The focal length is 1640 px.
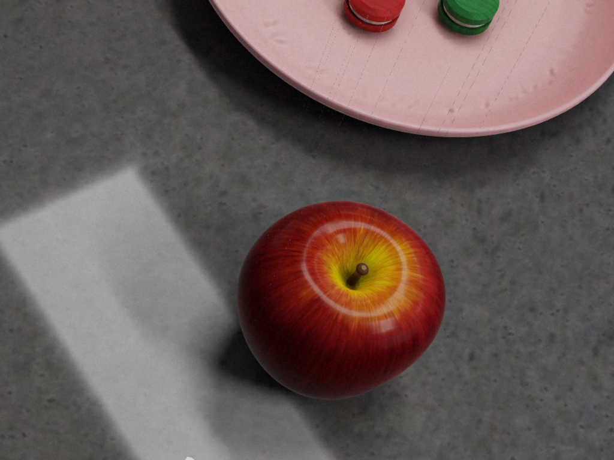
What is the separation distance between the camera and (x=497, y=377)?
73.1 centimetres

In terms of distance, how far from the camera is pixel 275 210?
74.9cm

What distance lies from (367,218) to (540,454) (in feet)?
0.455

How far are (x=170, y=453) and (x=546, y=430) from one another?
0.168 metres

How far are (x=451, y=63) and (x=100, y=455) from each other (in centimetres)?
26.8

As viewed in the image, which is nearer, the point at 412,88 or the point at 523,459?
the point at 523,459

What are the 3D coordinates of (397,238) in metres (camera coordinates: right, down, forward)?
(0.037, 0.004, 0.664)

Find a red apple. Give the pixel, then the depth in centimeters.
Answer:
(367, 347), 64.4 centimeters

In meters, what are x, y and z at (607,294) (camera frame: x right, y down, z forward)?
(0.140, 0.030, 0.767)

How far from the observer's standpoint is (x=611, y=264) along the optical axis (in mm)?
776

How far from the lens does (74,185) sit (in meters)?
0.732

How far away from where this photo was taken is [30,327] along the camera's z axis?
2.272 ft

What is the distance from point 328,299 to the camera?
0.641 metres

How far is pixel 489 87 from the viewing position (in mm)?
802

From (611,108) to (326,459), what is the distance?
0.251 m

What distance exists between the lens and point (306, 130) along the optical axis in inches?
30.50
